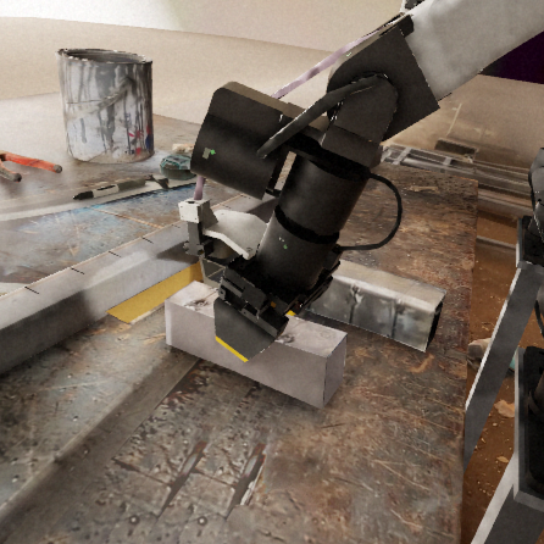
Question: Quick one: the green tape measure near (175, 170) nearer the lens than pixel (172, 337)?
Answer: nope

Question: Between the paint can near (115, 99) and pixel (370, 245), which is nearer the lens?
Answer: pixel (370, 245)

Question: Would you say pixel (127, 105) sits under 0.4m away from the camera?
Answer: nope

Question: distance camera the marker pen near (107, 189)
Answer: 0.835m

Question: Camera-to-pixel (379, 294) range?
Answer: 0.534m

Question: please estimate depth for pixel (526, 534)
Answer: 0.502m

